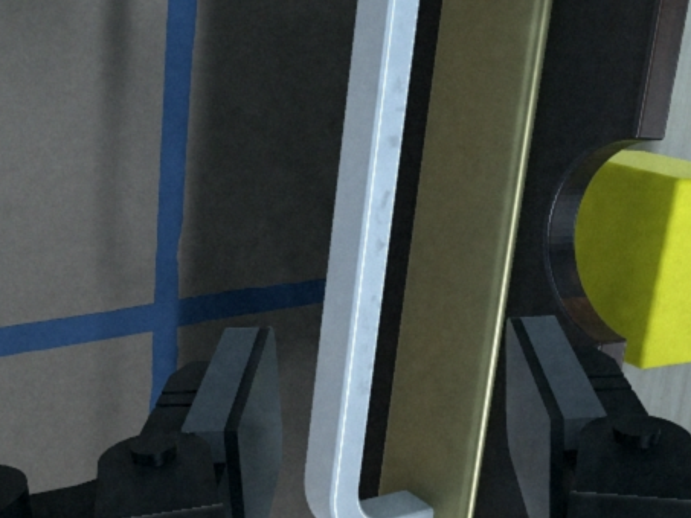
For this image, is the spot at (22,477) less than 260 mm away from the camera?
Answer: yes
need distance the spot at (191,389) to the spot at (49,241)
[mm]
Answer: Somewhere around 202 mm.
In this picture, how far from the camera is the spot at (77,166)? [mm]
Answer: Roughly 331 mm.
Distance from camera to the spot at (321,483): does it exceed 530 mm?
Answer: no
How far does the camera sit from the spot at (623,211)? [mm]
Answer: 265 mm.
